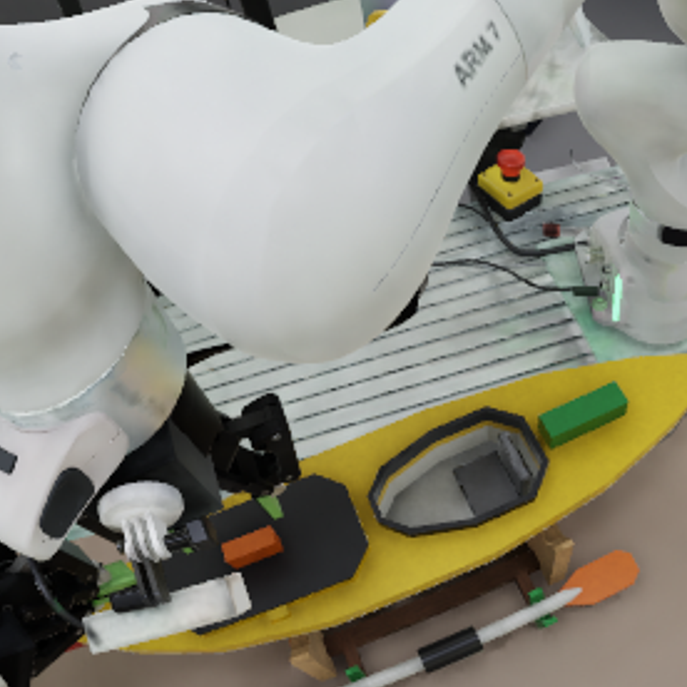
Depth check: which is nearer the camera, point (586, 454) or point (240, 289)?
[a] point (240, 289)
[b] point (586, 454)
a
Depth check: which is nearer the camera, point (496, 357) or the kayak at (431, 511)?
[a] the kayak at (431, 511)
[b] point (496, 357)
a
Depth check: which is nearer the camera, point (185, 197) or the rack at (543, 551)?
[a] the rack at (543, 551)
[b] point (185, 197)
b
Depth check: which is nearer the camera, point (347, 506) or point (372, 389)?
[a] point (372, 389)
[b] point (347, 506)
b
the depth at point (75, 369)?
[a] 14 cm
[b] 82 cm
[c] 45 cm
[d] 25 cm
d
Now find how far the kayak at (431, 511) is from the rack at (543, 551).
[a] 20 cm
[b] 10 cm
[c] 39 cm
b
